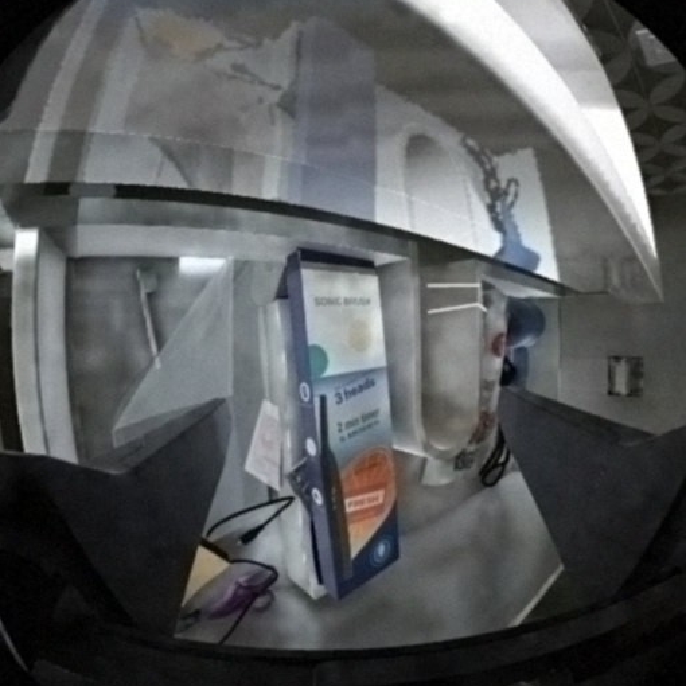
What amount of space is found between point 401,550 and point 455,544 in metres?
0.068

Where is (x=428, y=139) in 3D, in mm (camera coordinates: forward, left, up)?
(97, -25, 61)

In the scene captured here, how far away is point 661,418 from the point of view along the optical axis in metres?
1.013

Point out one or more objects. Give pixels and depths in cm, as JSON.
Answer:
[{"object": "toothbrush box", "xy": [331, 354], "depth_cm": 27.9}]

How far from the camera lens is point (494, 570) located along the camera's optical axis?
32.3 cm

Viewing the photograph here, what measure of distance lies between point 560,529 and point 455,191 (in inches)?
4.89

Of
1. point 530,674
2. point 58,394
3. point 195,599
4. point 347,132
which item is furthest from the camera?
point 195,599

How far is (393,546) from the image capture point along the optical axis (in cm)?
31.6

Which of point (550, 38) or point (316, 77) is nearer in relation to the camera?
point (316, 77)

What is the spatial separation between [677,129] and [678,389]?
0.903 meters

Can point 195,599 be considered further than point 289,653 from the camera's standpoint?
Yes

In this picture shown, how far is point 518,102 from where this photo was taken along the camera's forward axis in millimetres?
73

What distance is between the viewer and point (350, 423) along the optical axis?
287 millimetres

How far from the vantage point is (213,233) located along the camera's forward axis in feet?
0.708

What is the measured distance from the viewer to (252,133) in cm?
9.0

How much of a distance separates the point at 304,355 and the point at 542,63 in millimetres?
230

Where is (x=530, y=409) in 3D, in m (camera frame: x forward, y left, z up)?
(0.091, -0.051, -0.017)

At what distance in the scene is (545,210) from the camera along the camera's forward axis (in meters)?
0.147
